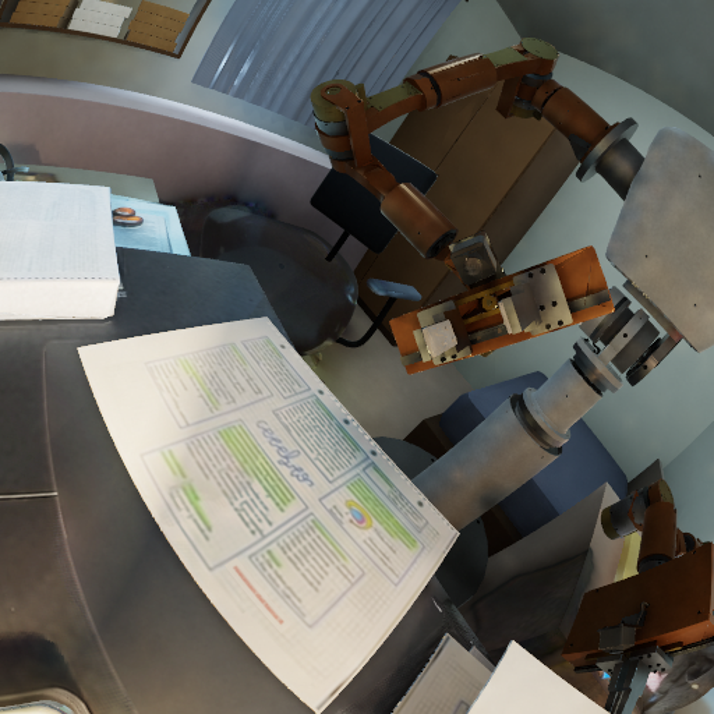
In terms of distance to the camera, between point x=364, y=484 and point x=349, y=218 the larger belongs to point x=349, y=218.
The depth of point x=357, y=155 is 435 millimeters.
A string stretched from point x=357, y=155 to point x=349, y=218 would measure 1030 millimeters.
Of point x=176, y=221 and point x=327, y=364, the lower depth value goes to point x=176, y=221.
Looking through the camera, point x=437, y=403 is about 2047 millimeters away.
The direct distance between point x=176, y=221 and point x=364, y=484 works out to 827 millimeters.
